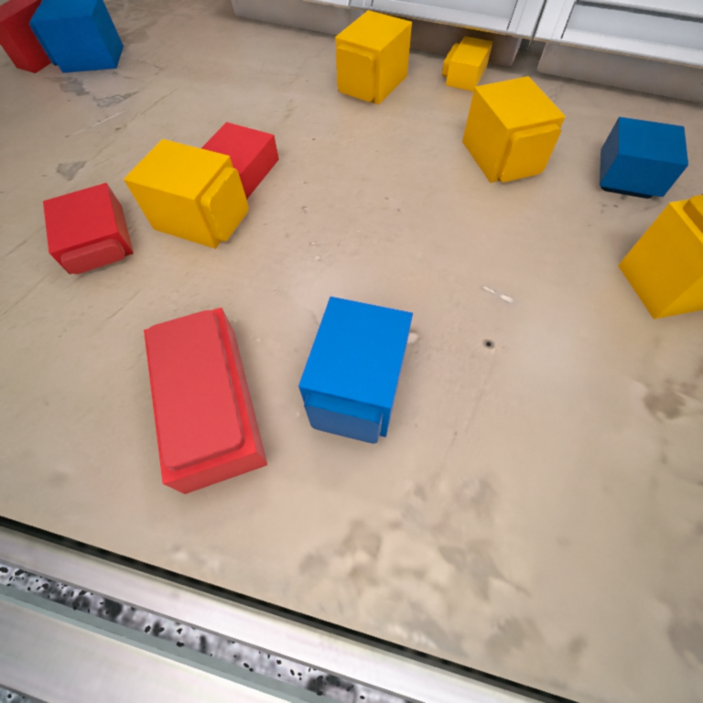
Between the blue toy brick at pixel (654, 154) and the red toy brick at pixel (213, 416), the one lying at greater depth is the blue toy brick.
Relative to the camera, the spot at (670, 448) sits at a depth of 156 mm.
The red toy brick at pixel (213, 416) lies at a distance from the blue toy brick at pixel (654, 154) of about 238 mm.
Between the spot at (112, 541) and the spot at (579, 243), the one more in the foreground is the spot at (112, 541).
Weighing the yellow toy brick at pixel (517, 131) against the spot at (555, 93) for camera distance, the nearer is the yellow toy brick at pixel (517, 131).
